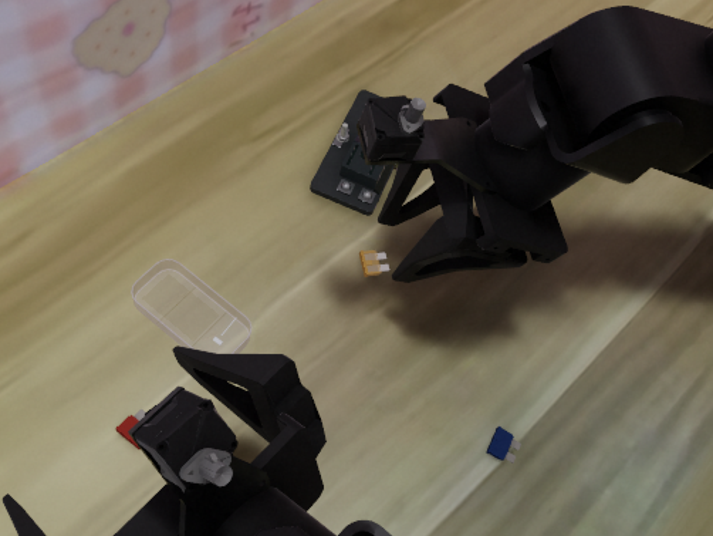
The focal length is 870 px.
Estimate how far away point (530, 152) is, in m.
0.45
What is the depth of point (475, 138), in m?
0.48
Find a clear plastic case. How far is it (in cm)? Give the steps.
Location: (213, 324)
Edge pixels: (171, 338), (211, 288)
Apparent size = sqrt((211 - 171)^2 + (338 - 288)^2) = 64 px
True size ≈ 4.0 cm
Depth = focal length * true size / apparent size = 870 * 4.0 / 64 = 54.4 cm
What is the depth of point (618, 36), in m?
0.43
